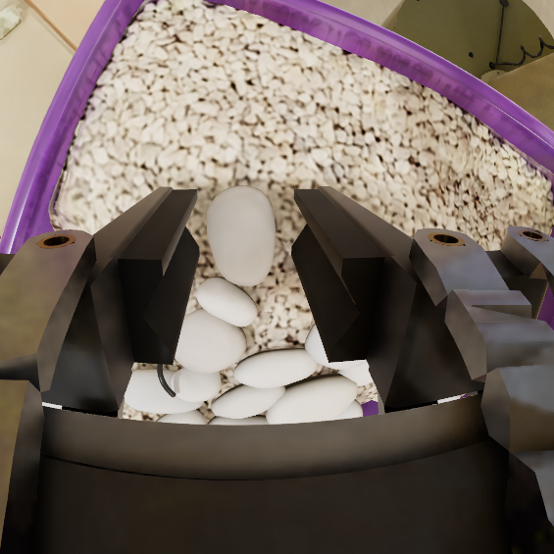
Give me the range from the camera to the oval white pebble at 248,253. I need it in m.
0.109 m.
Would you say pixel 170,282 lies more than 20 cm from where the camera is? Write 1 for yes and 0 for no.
0
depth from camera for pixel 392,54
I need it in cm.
10.8 cm.
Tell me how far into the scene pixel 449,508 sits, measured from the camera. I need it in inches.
0.7 in.
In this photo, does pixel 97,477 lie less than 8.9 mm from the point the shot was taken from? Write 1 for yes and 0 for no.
0
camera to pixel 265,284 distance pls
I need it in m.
0.128 m.
